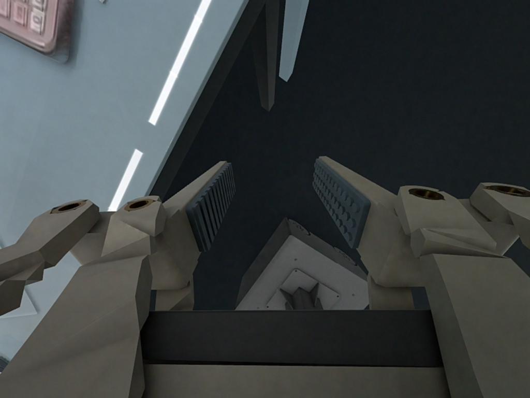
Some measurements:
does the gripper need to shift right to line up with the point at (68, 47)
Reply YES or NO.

NO

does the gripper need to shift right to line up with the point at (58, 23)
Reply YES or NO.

NO

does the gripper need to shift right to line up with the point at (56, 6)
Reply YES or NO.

NO

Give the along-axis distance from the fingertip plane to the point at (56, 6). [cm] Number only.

10.6

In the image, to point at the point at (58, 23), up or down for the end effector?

up

